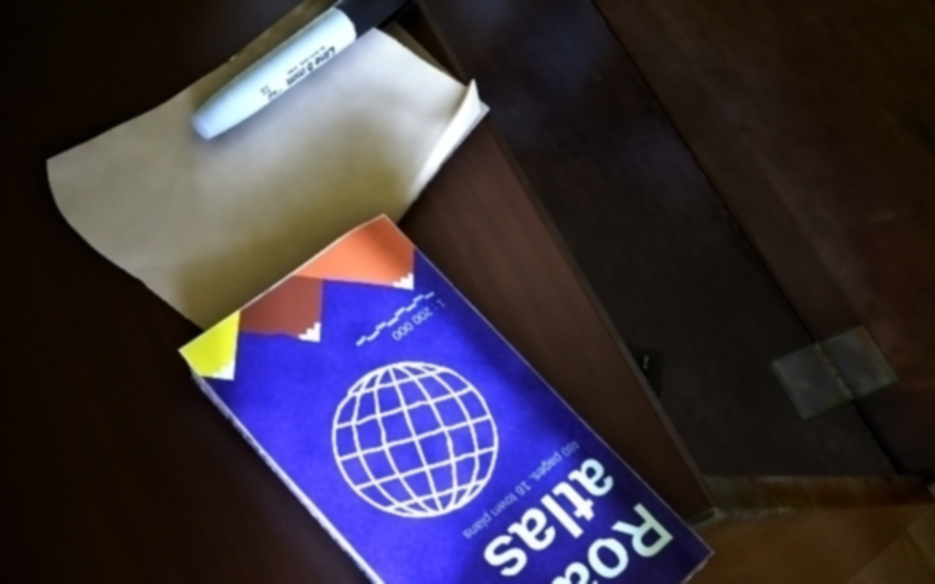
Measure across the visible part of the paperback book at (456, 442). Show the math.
Real size ≈ 10.5 cm
Endpoints: (344, 551), (533, 368)
Apparent size = √((533 - 344)² + (551 - 368)²) = 263 px
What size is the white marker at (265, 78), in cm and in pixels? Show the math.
Real size ≈ 8.7 cm
Endpoints: (196, 129), (349, 19)
Apparent size = √((349 - 196)² + (129 - 19)²) = 188 px
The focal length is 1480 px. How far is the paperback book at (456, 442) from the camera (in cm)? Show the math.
Distance = focal length · real size / apparent size = 1480 · 10.5 / 263 = 59.1 cm
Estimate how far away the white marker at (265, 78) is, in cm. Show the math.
Distance = focal length · real size / apparent size = 1480 · 8.7 / 188 = 68.5 cm
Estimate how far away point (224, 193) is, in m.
0.631
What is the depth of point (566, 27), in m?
1.033
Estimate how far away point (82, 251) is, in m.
0.612
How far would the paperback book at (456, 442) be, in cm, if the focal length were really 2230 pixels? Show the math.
Distance = focal length · real size / apparent size = 2230 · 10.5 / 263 = 89.0 cm
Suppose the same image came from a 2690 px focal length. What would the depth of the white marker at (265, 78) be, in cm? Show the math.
Distance = focal length · real size / apparent size = 2690 · 8.7 / 188 = 124.5 cm
